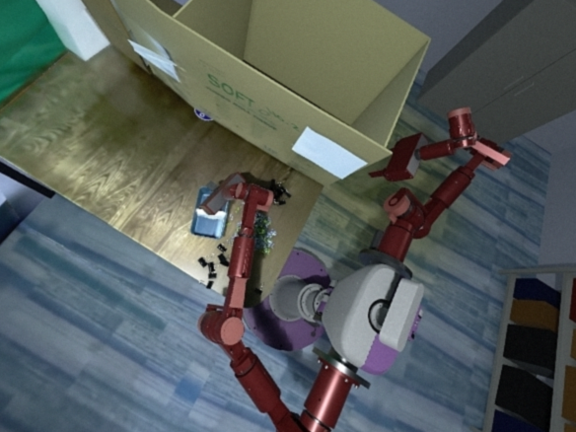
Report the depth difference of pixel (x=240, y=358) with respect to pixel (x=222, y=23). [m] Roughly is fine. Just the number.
-0.23

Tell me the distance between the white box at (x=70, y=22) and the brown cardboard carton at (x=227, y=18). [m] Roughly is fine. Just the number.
0.65

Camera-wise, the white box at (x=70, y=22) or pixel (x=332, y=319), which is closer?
pixel (x=332, y=319)

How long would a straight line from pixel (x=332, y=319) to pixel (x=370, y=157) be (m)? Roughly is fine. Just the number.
0.51

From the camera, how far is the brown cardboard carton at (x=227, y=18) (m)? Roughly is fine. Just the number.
1.02

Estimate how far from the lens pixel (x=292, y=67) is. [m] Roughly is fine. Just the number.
1.37

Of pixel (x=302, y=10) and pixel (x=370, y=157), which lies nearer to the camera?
pixel (x=370, y=157)

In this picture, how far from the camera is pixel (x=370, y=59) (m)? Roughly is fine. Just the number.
1.15

